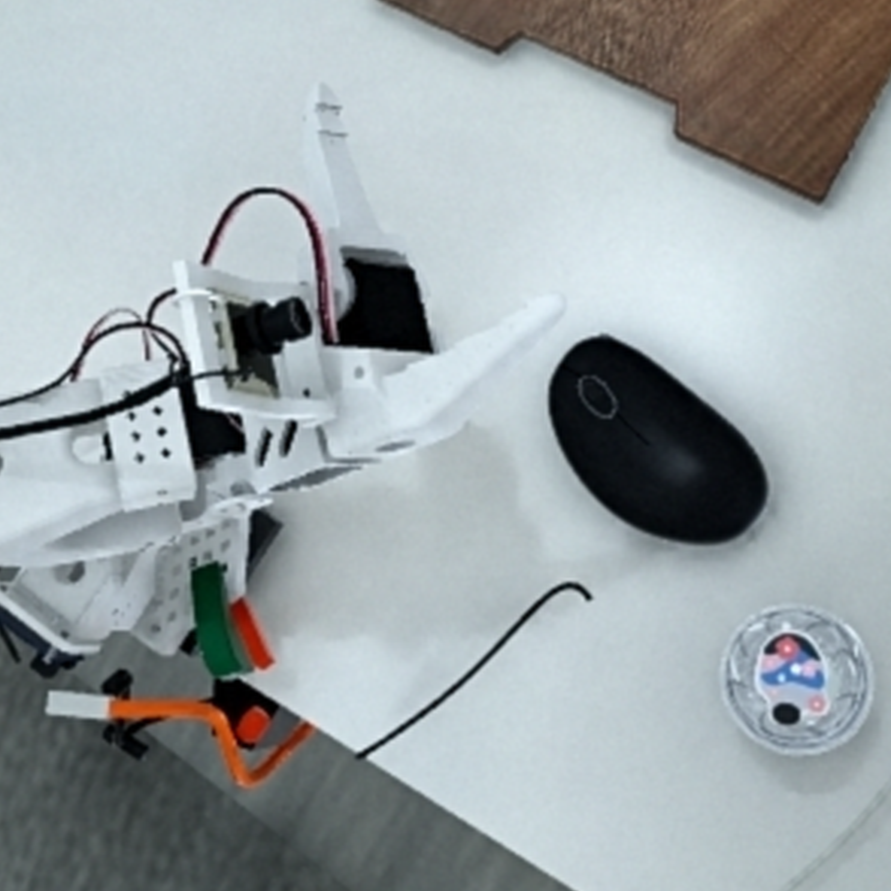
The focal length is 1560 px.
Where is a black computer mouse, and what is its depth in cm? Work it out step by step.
Position in the image: (598, 401)
Endpoints: (552, 372), (748, 530)
Size in pixels = sqrt((748 - 552)**2 + (530 - 372)**2) = 252 px
True size ~ 11.4 cm
Depth = focal length * true size / size in pixels = 1560 * 11.4 / 252 = 70.6 cm
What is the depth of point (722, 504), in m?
0.691
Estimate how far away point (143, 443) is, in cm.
58.2
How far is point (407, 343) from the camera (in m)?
0.542
